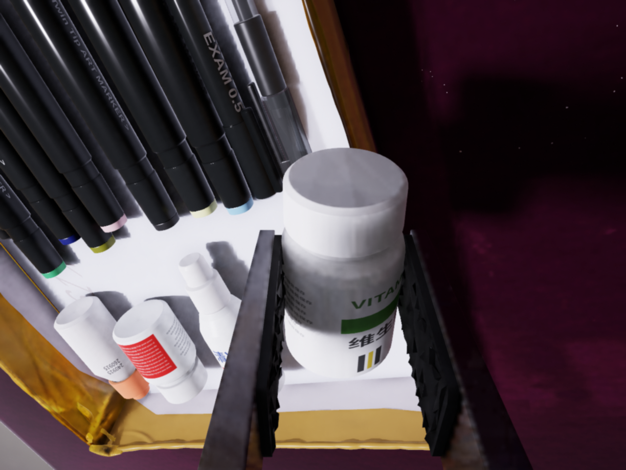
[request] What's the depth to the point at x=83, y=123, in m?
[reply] Its depth is about 0.216 metres.
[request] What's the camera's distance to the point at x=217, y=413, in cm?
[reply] Maybe 8.1 centimetres.
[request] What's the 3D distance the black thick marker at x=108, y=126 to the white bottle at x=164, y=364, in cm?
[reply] That's roughly 13.2 centimetres.
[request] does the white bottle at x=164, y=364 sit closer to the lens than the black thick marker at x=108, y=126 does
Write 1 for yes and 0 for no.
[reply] 0
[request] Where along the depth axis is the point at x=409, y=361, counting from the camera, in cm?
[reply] The point at x=409, y=361 sits about 11.7 centimetres away.
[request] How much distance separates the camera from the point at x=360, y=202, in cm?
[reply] 10.5 centimetres or so.
